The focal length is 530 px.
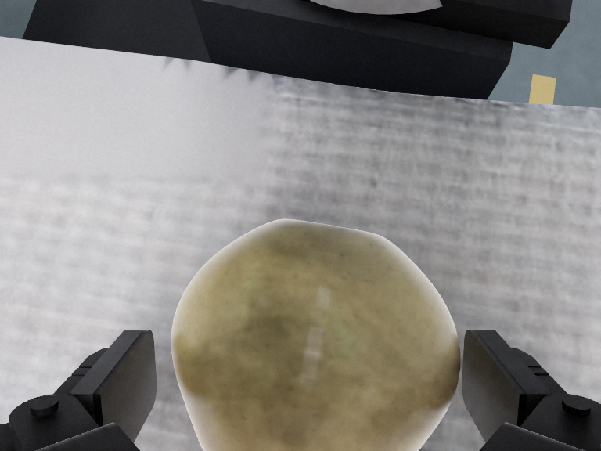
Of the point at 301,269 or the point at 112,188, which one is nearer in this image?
the point at 301,269

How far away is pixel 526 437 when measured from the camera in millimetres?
82

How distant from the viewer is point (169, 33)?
895 mm

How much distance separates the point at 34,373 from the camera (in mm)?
187

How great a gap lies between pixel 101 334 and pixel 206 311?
85 millimetres

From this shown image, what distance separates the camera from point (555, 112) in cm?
21.1

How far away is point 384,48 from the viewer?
9.10 inches

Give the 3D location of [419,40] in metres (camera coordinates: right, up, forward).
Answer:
(0.050, 0.078, 0.223)

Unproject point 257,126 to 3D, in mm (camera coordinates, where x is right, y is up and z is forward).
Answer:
(-17, 40, 212)

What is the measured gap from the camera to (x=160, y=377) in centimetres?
18.6

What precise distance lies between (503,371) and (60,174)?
0.17m

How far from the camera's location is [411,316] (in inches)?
4.74

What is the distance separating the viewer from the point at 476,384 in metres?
0.13

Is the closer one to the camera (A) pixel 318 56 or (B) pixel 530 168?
(B) pixel 530 168

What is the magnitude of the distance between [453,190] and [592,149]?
57 millimetres

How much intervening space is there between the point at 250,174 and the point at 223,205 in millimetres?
16

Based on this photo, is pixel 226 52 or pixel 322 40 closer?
pixel 322 40
